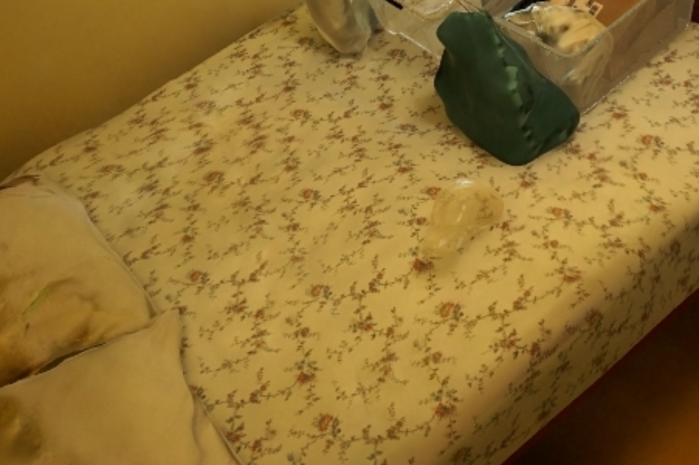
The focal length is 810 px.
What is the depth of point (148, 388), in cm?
169.5
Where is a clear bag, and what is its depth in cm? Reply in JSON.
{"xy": [473, 205], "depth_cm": 184.3}
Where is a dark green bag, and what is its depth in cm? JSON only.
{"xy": [513, 112], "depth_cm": 193.1}
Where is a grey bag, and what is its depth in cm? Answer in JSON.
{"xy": [338, 5], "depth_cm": 242.9}
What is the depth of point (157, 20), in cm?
277.2
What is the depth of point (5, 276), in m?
1.882
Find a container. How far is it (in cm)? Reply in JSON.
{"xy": [637, 36], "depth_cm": 212.0}
